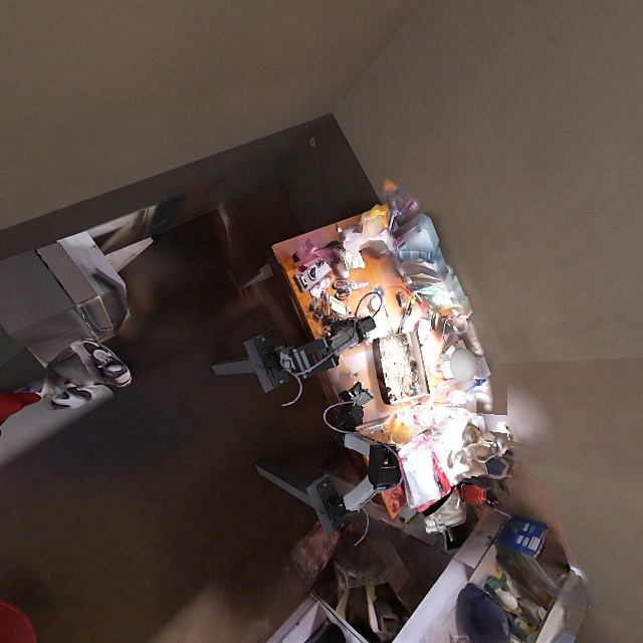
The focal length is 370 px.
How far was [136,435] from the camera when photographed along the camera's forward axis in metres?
1.870

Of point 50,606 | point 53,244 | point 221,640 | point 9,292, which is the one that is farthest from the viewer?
point 221,640

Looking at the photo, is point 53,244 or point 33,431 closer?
point 53,244

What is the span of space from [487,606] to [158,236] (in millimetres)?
2444

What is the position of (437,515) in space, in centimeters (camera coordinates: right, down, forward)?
(57.0, 95.5, 181.8)

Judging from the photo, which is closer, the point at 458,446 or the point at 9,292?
the point at 9,292

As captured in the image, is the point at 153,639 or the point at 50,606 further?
the point at 153,639

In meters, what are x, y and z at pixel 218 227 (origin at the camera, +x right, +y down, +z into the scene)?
(-0.621, -0.567, 2.232)

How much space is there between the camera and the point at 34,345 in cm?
143.1

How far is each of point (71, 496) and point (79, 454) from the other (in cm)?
18.6

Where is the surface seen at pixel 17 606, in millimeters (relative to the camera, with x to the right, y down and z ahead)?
(-1290, 1209, 1570)

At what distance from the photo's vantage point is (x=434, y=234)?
5.477 ft

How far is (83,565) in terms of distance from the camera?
1696 millimetres

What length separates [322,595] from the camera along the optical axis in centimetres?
222.2

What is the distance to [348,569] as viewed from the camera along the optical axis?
205.2 centimetres

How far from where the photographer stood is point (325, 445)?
237.1 cm

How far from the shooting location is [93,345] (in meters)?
1.669

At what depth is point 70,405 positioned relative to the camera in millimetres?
1757

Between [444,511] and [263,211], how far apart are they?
6.558ft

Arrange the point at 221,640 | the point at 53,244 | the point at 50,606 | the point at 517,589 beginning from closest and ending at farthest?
the point at 53,244, the point at 50,606, the point at 517,589, the point at 221,640

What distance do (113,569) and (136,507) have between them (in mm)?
271

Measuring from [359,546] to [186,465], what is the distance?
3.644ft

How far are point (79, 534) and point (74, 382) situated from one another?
699 mm
